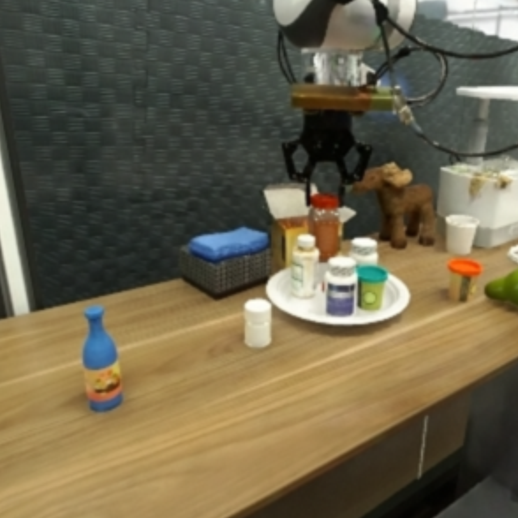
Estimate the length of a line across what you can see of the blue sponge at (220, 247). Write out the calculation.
Actual size ≈ 12.5 cm
Edges: (189, 253), (267, 238)
Apparent size = √((267 - 189)² + (253 - 238)²) = 79 px
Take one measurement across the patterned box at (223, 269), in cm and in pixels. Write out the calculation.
Actual size ≈ 14.9 cm
Edges: (180, 268), (271, 272)
Apparent size = √((271 - 180)² + (272 - 268)²) = 91 px
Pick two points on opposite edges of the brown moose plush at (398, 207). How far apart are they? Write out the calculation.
Actual size ≈ 11.8 cm
Edges: (380, 219), (431, 188)
Apparent size = √((431 - 380)² + (219 - 188)²) = 60 px
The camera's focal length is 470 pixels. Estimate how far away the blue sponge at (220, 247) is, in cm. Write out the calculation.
Depth = focal length · actual size / apparent size = 470 · 12.5 / 79 = 74.4 cm
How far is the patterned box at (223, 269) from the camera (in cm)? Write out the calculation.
Depth = focal length · actual size / apparent size = 470 · 14.9 / 91 = 77.0 cm
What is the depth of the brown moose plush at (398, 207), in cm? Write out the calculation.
Depth = focal length · actual size / apparent size = 470 · 11.8 / 60 = 92.4 cm
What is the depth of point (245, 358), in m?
0.578
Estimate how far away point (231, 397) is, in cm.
50.9
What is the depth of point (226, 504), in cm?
38.3
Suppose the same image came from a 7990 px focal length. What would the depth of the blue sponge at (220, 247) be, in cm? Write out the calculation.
Depth = focal length · actual size / apparent size = 7990 · 12.5 / 79 = 1264.2 cm
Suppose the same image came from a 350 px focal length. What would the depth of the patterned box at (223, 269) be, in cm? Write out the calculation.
Depth = focal length · actual size / apparent size = 350 · 14.9 / 91 = 57.3 cm
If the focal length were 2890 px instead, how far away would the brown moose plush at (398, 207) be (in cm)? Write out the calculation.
Depth = focal length · actual size / apparent size = 2890 · 11.8 / 60 = 568.4 cm
